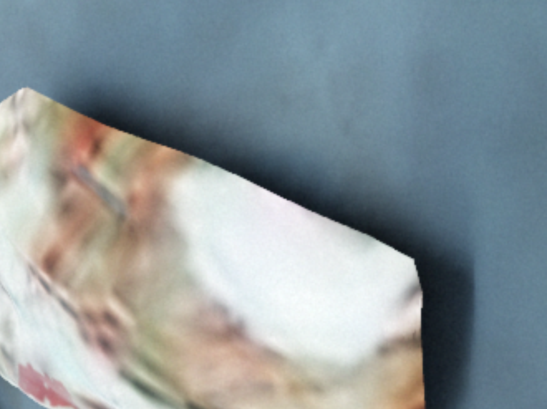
**Point (453, 280) — depth? Answer in inches. Reply in plain English.**
It's about 7.9 inches away.

**Camera-to-point (241, 110) range? Answer in inches. Reply in plain English.**
The depth is 9.3 inches.

**How far away does point (148, 133) sit from the point where this was shot? Answer in inches. Reply in plain English.**
Somewhere near 10.3 inches.

**What's the z-distance of the snack bag at (295, 305) from the camera? Answer in inches. Reply in plain English.**
Somewhere near 7.8 inches.

**Please determine whether point (156, 217) is closer to the camera than point (522, 255). Reply YES or NO.**
NO

**If you stretched a string from the snack bag at (295, 305) straight to point (332, 101), how long would it be? Answer in inches. Reply in plain English.**
Estimated: 1.9 inches.

**What's the camera depth reading for point (332, 101)? Answer in inches. Reply in plain English.**
It's about 8.5 inches away.

